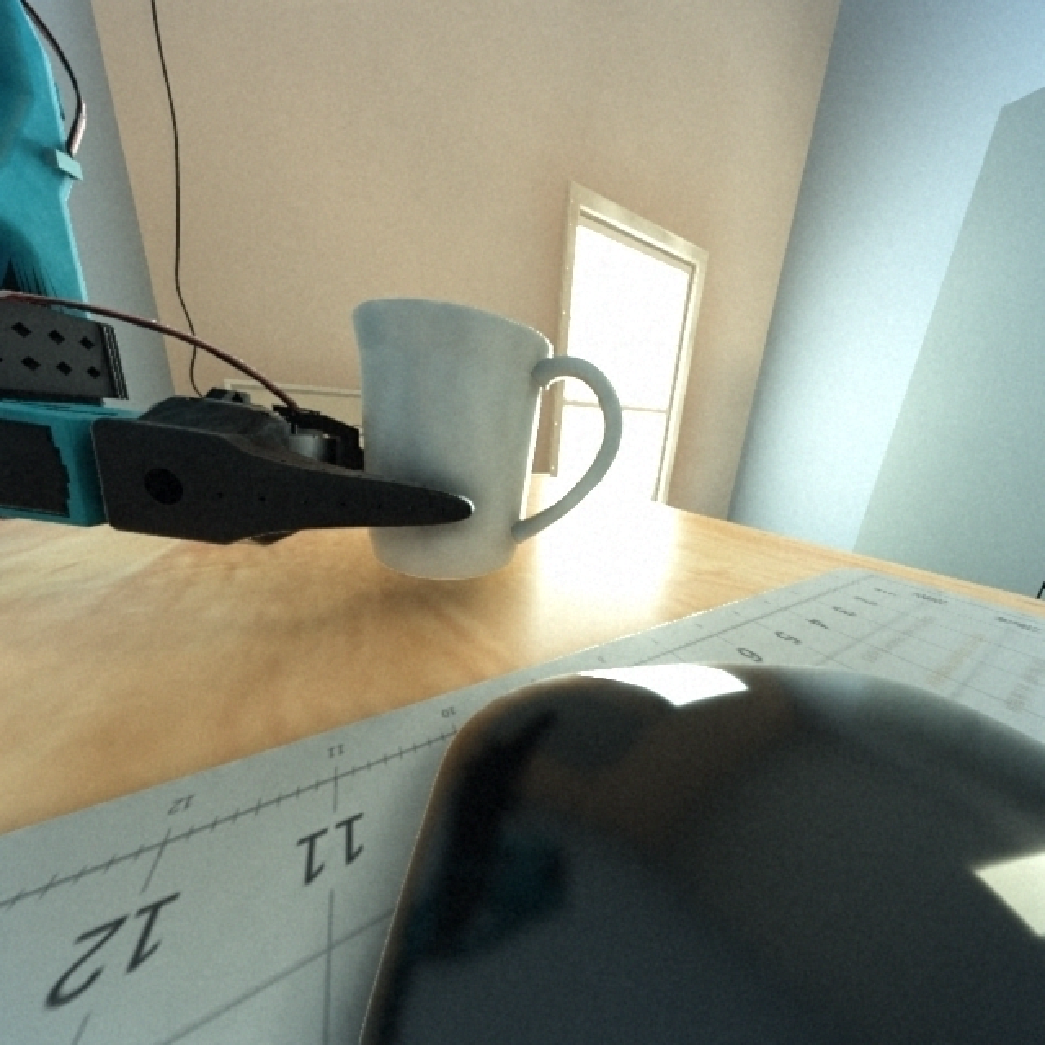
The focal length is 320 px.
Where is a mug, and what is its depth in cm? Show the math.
Location: (456, 436)
Opposite edges: (364, 443), (623, 423)
Size in the image = √((623 − 364)² + (443 − 423)²) = 260 px
True size ≈ 9.6 cm
Depth = focal length × true size ÷ size in the image = 320 × 9.6 ÷ 260 = 11.8 cm
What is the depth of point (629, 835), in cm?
3.4
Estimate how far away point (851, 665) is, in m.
0.110
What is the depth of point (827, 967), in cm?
2.5
